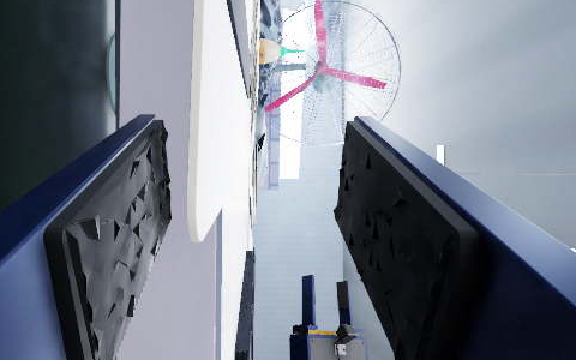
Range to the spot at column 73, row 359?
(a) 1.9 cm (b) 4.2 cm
b

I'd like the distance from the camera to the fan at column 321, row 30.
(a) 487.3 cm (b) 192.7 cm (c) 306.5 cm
b

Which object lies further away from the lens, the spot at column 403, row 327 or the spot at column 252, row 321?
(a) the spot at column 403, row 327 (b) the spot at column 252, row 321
b

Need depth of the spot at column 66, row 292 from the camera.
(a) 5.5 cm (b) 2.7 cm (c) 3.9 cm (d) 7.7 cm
c

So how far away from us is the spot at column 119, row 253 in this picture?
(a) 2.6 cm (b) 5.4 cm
b

